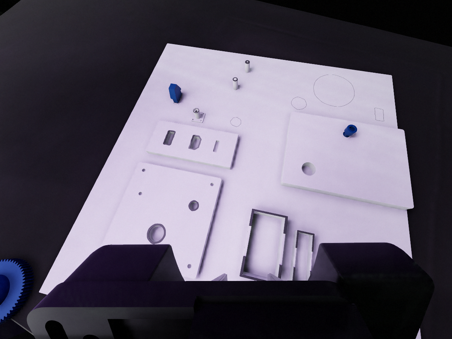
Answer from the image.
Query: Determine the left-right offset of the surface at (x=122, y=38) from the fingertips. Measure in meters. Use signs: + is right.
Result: -0.233
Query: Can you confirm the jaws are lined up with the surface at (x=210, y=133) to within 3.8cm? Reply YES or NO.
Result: NO
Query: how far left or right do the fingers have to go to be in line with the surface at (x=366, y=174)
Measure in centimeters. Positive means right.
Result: +14.5
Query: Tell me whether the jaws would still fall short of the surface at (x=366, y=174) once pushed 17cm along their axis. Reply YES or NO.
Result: NO
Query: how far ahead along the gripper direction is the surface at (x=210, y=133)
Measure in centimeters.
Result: 15.1
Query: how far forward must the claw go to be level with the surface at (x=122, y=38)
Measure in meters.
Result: 0.299
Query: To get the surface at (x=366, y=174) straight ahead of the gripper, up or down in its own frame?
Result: up
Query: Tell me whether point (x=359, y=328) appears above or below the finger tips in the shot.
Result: below
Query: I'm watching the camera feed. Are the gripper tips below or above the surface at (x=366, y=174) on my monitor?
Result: below
